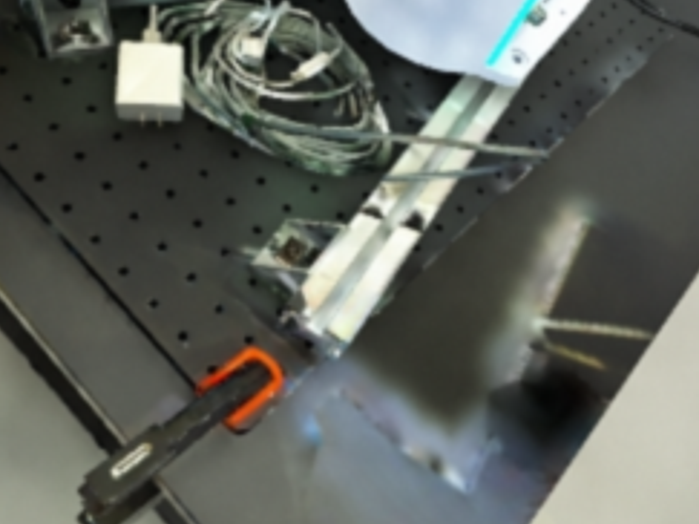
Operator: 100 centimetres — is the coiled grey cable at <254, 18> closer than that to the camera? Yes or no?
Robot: yes
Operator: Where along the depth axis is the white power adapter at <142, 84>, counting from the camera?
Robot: approx. 43.9 centimetres
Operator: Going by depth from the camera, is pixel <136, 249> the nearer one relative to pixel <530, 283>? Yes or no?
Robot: yes
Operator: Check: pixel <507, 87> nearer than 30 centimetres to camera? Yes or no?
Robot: no
